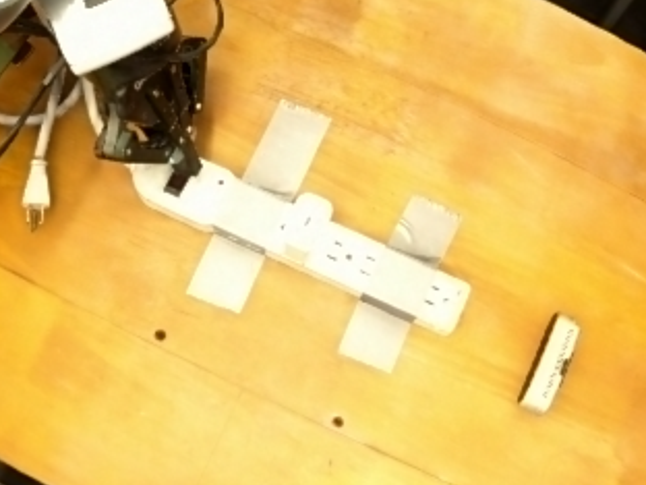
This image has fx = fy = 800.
In this image, is the surface at (437,401) over 30 centimetres away from the camera? Yes or no? Yes
In this image, is the duct tape located at (406,268) over 30 centimetres away from the camera? Yes or no? Yes
In this image, is the white power strip located at (355,255) over 40 centimetres away from the camera? Yes or no? Yes
